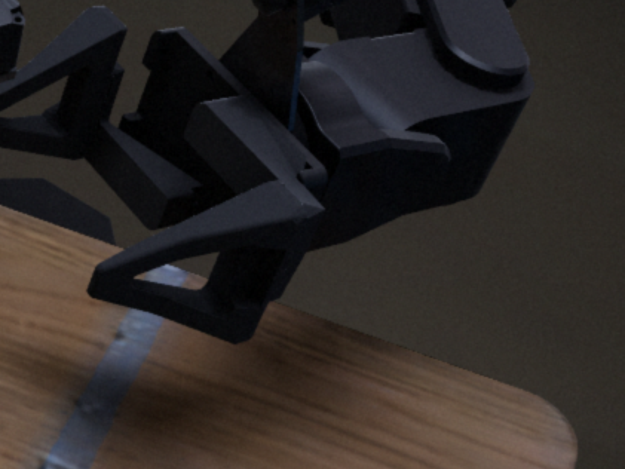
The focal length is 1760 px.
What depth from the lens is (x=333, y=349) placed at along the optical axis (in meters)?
0.872

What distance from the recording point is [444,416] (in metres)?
0.856

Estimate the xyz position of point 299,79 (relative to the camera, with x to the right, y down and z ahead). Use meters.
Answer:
(-0.005, -0.060, 0.682)

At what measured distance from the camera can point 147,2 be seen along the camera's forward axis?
2490mm

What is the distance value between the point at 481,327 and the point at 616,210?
32.3 cm

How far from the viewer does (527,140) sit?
243.6 centimetres

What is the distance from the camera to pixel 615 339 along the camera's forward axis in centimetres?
218.9

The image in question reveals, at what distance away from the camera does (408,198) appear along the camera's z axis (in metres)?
0.756

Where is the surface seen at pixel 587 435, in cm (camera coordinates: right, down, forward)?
(31.5, 23.1, 206.4)

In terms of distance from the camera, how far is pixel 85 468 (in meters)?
0.788

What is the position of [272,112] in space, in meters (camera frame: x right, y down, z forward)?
(-0.016, -0.048, 0.692)

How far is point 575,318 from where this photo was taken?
7.220ft

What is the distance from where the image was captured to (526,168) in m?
2.391

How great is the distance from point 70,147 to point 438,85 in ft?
0.533
